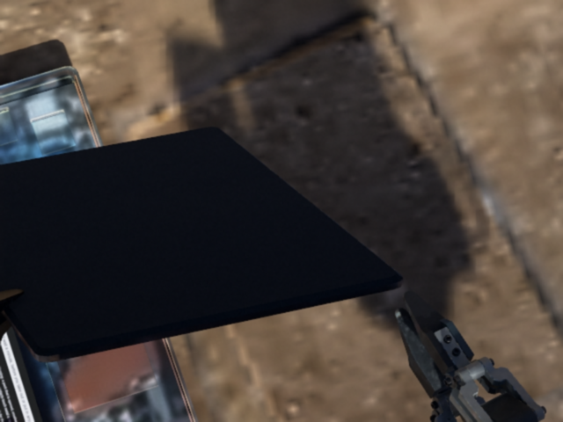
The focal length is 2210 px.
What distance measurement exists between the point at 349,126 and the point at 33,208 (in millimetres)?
376

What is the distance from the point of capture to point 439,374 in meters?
1.405

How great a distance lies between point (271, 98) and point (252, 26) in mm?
59

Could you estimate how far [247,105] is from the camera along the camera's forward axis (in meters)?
1.670

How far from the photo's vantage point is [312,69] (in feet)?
5.517

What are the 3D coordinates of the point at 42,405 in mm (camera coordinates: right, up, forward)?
(-171, -140, 1583)

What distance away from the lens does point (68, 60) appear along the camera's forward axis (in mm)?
1671

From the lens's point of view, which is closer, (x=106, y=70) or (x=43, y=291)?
(x=43, y=291)

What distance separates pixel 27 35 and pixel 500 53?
36.2 cm

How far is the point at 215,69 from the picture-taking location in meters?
1.676

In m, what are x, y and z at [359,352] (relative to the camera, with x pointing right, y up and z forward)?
(0.057, -0.104, 1.621)

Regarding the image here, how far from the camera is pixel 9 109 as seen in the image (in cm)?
164.0

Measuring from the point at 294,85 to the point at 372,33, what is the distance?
7.5 cm

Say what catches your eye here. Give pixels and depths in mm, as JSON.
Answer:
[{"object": "dark laptop cover", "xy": [215, 239], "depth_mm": 1292}]

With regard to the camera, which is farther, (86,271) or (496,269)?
(496,269)

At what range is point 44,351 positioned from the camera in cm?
115.8

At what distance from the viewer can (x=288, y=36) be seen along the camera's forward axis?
1.688 meters

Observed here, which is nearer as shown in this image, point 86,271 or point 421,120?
point 86,271
